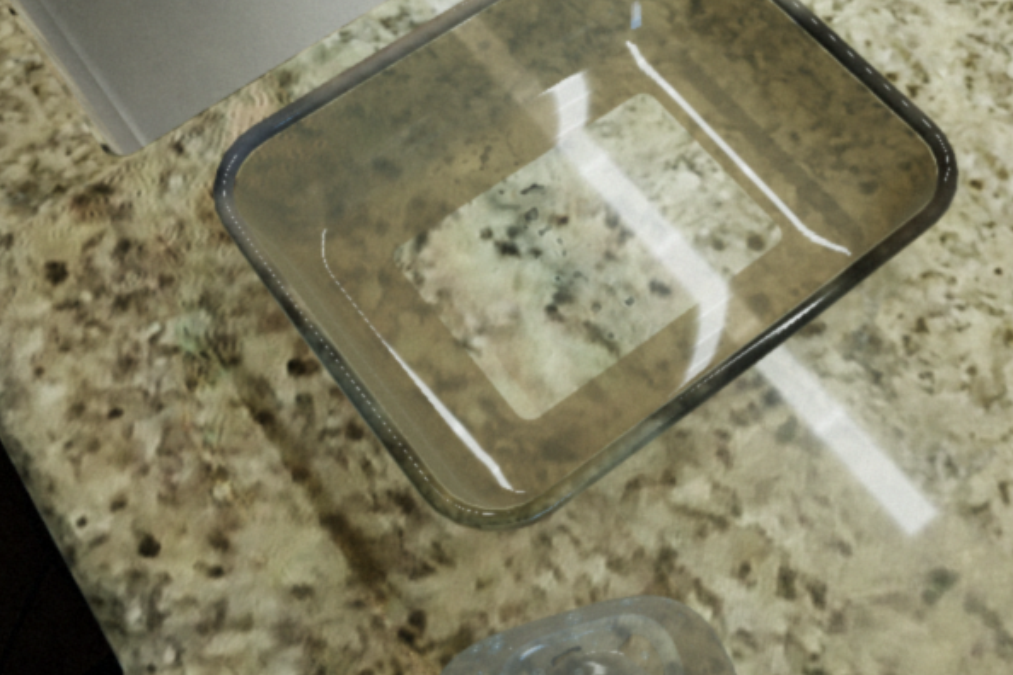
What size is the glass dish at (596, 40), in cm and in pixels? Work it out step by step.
Actual size ≈ 21.1 cm
Edges: (329, 374), (816, 15)
Size in the image = √((816 − 329)² + (374 − 15)²) = 605 px
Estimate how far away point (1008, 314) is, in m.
0.321
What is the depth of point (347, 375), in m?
0.253
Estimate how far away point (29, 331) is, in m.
0.317
